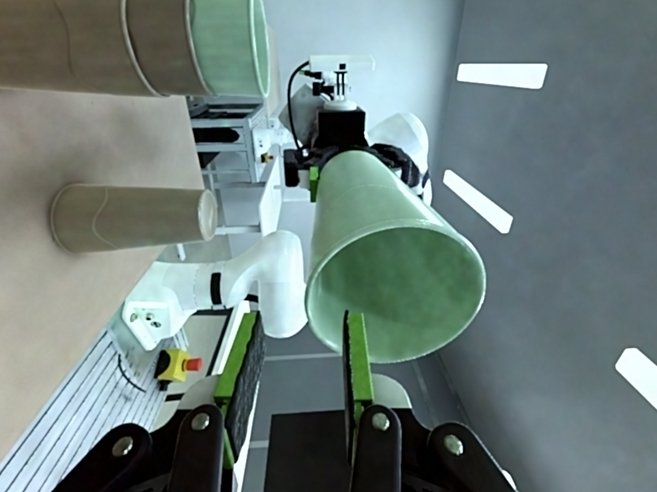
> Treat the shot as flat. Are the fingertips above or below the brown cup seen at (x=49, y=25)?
below
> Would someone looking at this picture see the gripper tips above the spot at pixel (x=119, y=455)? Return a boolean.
true
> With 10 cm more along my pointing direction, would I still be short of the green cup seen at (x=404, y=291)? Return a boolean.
false
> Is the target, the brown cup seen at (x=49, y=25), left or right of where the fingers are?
left
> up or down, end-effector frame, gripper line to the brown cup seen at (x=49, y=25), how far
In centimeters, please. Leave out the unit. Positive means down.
-13.1
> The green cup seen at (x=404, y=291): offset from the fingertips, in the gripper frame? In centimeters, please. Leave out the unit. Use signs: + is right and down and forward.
+6.2, +3.2, +6.2
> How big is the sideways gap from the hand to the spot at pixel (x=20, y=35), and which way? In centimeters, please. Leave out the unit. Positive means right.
-22.1
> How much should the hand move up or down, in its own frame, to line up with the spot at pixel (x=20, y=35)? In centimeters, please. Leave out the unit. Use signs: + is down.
-12.4
